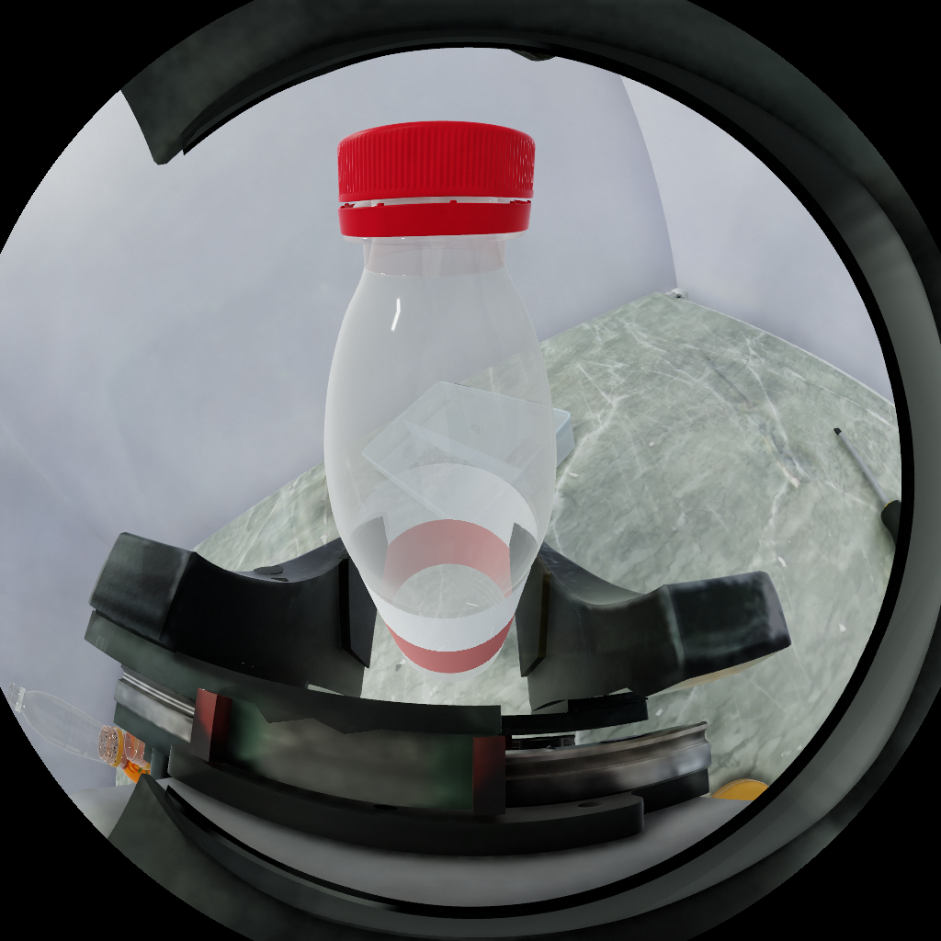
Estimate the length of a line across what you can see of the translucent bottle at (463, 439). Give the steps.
Real size ≈ 4.8 cm
Edge pixels: (324, 439), (555, 439)
Size in pixels = 555 − 324 = 231 px
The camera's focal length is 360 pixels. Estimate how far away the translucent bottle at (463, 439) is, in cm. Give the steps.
Depth = focal length × real size ÷ size in pixels = 360 × 4.8 ÷ 231 = 7.5 cm
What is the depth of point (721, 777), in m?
0.106
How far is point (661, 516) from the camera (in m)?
0.239
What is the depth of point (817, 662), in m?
0.118
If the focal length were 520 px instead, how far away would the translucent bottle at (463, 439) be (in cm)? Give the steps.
Depth = focal length × real size ÷ size in pixels = 520 × 4.8 ÷ 231 = 10.8 cm
